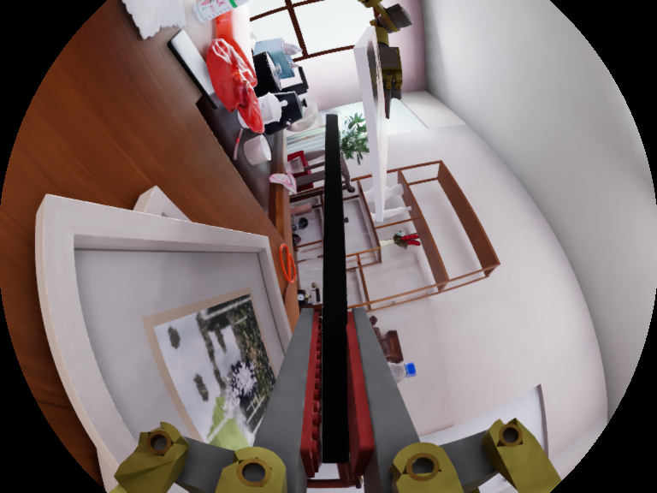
Relative to my fingers, the phone at [189, 56] is on my left.
Projected onto the approach axis, the distance from the fingertips to the orange scissors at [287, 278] comes to 38 centimeters.
The red plastic bag at [221, 60] lies ahead of the gripper tips, along the gripper axis, by 28 centimeters.
Depth aside, aligning with the red plastic bag at [221, 60] needs a move of 19 centimeters left and 30 centimeters up.
In the left-right direction, the orange scissors are displaced from the claw by 9 centimeters left.
Moving straight along its axis, the tool tip reaches the level of the phone at [189, 56] after 21 centimeters.
